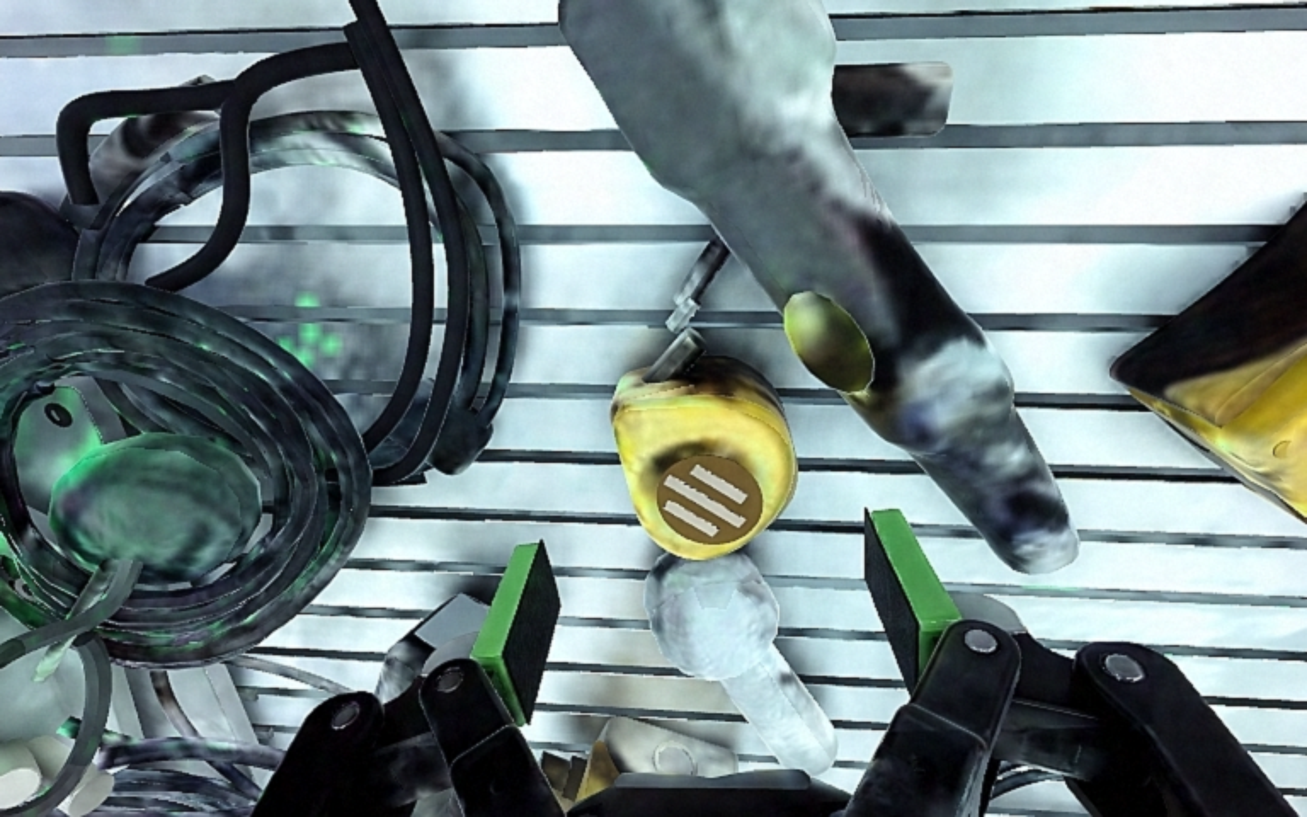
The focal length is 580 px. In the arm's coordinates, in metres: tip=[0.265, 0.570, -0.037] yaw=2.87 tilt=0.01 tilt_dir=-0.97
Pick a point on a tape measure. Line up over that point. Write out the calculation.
Tape measure: pixel (720, 460)
Going straight down, the gripper lands at: (702, 473)
Gap right in the picture ≈ 0.006 m
Gap up in the picture ≈ 0.003 m
Picture right, in the arm's axes = (cos(yaw), sin(yaw)) = (cos(2.87), sin(2.87)) = (-0.963, 0.268)
Picture up, in the arm's axes = (-sin(yaw), cos(yaw)) = (-0.268, -0.963)
Move = gap right × picture right + gap up × picture up = 0.006 × (-0.963, 0.268) + 0.003 × (-0.268, -0.963) = (-0.007, -0.001) m
Target = tip + move = (0.265, 0.570) + (-0.007, -0.001) = (0.258, 0.569) m
Distance to move = √((-0.007)² + (-0.001)²) = 0.007 m
Lined up already (within 0.02 m)? 0.007 < 0.02, so yes
